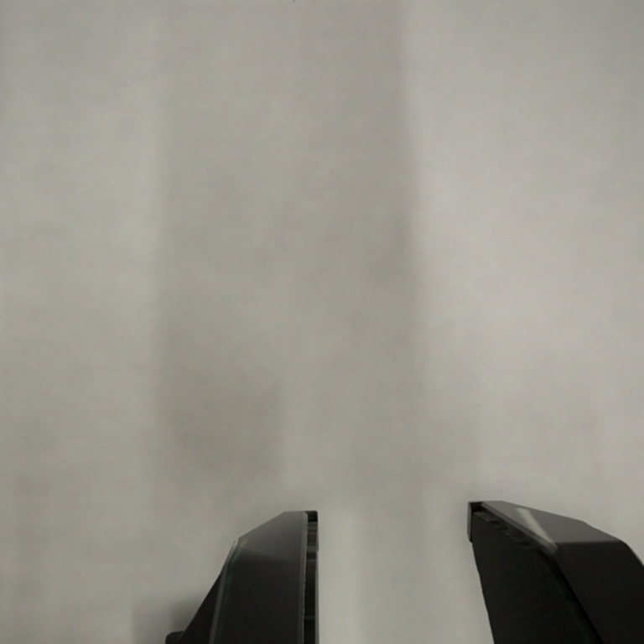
> what sideways move puts the gripper in line with pixel (168, 346), in m?
0.041 metres left
> What's the offset between my fingertips and pixel (641, 85), per axis of my own frame, in m?
0.060 metres right, 0.063 metres up, 0.075 metres forward
> In the gripper's frame of reference, is pixel (168, 346) up or down from the jaws' axis, and how much, in m?
0.012 metres up
